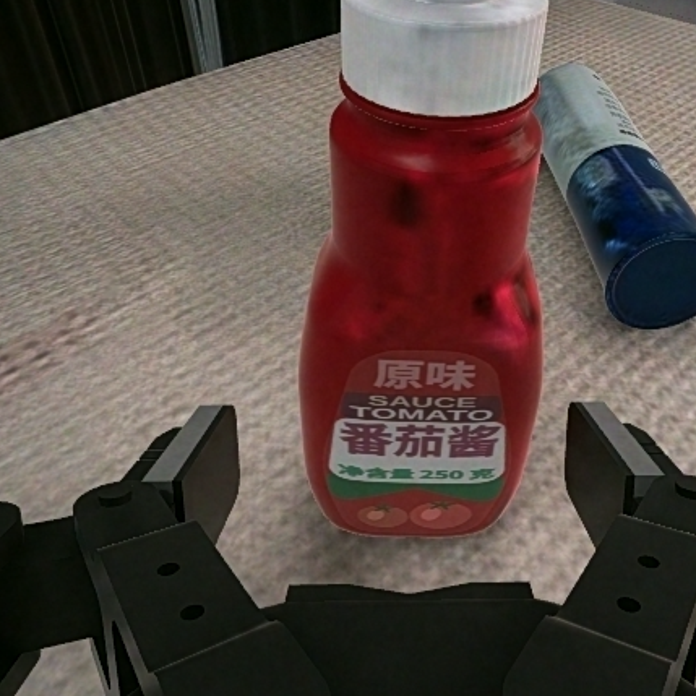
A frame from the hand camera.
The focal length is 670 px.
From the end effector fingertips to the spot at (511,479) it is 46mm.
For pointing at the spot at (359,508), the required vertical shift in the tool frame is down.
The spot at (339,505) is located 47mm from the end effector's fingertips.
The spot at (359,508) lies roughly 45mm from the fingertips.
